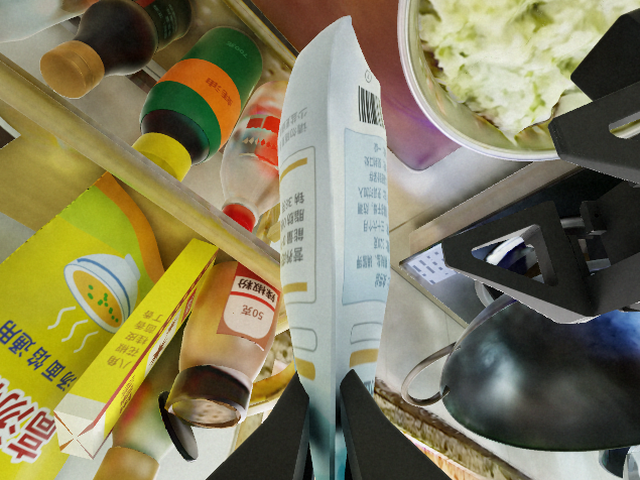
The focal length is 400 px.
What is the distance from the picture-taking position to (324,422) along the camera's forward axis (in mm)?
77

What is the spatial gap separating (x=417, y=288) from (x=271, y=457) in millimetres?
706

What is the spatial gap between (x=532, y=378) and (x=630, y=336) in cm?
13.1

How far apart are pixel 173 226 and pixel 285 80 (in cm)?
28.8

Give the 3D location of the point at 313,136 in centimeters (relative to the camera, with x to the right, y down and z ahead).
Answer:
(-0.2, -3.0, 11.7)

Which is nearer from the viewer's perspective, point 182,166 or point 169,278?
point 169,278

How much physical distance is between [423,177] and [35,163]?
465 mm

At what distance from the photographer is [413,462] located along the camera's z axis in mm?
62

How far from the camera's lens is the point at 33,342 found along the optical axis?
0.682ft

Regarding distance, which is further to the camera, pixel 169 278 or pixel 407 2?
pixel 407 2

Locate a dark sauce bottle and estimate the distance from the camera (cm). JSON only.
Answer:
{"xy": [112, 50], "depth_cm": 32.9}

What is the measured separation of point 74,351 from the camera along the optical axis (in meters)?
0.23

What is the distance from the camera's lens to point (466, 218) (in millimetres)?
544

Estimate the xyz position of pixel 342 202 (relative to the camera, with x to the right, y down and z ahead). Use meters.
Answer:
(0.006, -0.010, 0.110)

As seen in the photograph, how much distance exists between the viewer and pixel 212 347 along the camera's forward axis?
23.9 centimetres

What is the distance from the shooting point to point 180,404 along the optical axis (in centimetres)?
23.0

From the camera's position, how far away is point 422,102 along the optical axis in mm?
374

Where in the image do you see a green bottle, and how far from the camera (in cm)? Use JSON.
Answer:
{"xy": [198, 103], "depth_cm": 34.2}

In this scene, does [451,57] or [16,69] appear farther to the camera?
[451,57]
